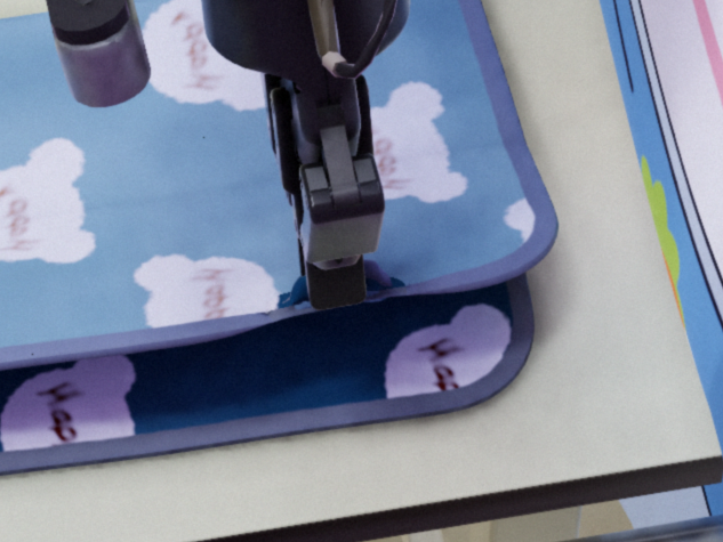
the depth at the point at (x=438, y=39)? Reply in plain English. Approximately 1.40 m.
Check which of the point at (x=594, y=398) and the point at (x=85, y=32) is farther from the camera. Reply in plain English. My answer is the point at (x=594, y=398).
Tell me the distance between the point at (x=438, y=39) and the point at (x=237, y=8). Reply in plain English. It comes to 0.25 m.
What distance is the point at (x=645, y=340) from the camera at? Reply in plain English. It's about 1.34 m away.
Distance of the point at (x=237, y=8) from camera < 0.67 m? no
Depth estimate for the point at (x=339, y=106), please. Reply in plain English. Looks like 1.19 m.
